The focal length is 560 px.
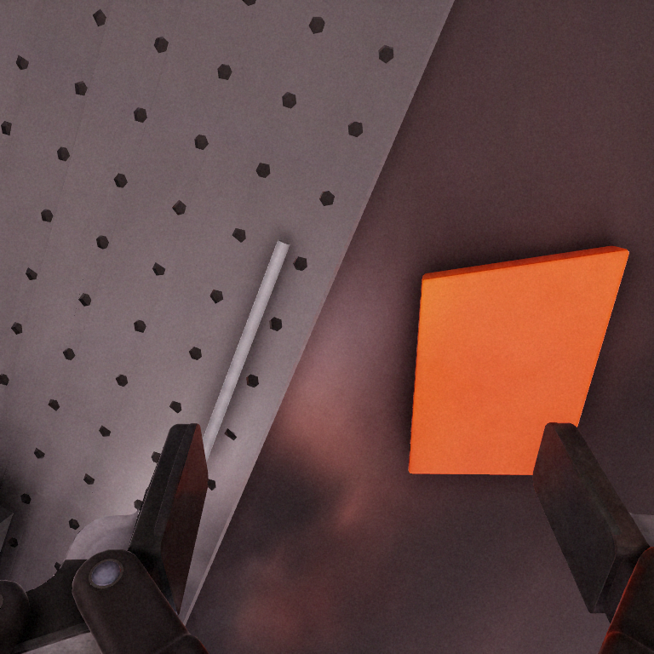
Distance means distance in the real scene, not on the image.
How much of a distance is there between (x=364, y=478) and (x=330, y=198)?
4.50 inches

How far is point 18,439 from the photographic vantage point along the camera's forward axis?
9.67 inches

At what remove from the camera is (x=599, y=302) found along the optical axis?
182mm

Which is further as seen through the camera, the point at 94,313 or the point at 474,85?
the point at 94,313

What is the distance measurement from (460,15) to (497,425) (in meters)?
0.141

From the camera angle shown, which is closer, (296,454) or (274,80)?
(274,80)

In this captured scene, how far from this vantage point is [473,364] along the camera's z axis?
0.195 metres

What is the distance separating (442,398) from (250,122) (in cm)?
12.0

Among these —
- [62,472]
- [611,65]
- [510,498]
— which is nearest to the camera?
[611,65]

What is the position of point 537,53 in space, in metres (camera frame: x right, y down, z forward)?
(0.070, -0.092, 0.186)

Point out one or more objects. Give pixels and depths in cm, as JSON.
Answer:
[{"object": "orange block", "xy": [478, 405], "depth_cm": 19.8}]

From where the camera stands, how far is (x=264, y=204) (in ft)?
0.662

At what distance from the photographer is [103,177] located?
21.2 centimetres

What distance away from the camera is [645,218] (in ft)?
0.623

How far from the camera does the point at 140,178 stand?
20.9 cm

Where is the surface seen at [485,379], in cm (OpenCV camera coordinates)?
(5.6, 1.8, 19.5)

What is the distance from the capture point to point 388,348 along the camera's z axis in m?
0.217

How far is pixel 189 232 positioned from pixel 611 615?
0.571ft
